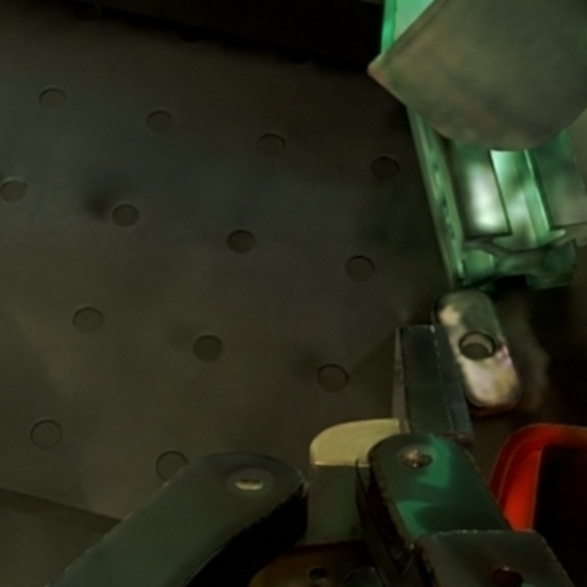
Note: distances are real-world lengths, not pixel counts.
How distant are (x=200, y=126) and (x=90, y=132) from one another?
0.024 meters

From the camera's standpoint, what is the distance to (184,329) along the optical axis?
230 millimetres

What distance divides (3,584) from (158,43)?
0.412 feet

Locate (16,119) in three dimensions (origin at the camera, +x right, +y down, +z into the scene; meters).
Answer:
(-0.062, -0.039, 0.254)

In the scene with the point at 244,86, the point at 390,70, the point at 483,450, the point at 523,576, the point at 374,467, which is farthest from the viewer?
the point at 244,86

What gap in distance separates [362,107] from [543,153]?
5.0 centimetres

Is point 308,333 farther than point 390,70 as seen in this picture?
Yes

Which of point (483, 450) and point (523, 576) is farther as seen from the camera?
point (483, 450)

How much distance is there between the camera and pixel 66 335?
229mm

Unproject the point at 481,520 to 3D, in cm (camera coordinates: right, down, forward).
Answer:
(1.8, 2.2, 11.1)

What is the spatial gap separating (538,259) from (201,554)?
13.5 cm

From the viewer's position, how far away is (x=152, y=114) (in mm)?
256

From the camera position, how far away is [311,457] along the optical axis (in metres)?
0.135

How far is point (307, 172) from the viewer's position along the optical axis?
0.812ft

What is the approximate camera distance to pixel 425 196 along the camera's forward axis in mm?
245

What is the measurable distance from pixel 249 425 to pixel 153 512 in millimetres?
107

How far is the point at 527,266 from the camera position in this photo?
0.225 m

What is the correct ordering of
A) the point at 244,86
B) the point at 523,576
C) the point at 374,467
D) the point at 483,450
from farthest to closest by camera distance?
the point at 244,86 > the point at 483,450 > the point at 374,467 > the point at 523,576

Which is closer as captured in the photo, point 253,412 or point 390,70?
point 390,70

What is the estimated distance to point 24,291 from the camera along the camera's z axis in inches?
9.21

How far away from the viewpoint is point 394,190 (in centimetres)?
24.5

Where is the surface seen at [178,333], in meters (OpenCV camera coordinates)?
(-0.023, 0.008, 0.229)
